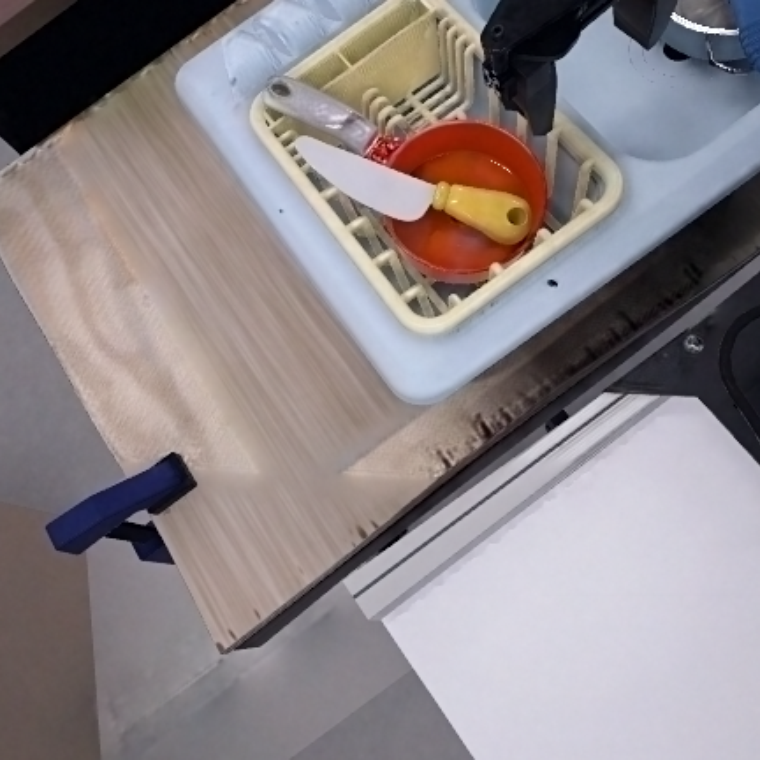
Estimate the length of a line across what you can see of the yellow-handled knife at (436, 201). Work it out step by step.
Real size: about 12.3 cm
Edges: (311, 165), (531, 228)
Size in pixels = sqrt((531 - 311)^2 + (228 - 165)^2) = 229 px
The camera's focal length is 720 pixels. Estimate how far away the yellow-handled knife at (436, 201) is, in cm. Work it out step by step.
Distance from the camera = focal length * real size / size in pixels = 720 * 12.3 / 229 = 38.7 cm
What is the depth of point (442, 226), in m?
0.412
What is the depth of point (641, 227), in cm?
35.2
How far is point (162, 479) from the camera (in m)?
0.434
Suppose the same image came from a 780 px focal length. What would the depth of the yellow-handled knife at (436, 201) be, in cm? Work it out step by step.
Distance from the camera = focal length * real size / size in pixels = 780 * 12.3 / 229 = 41.9 cm
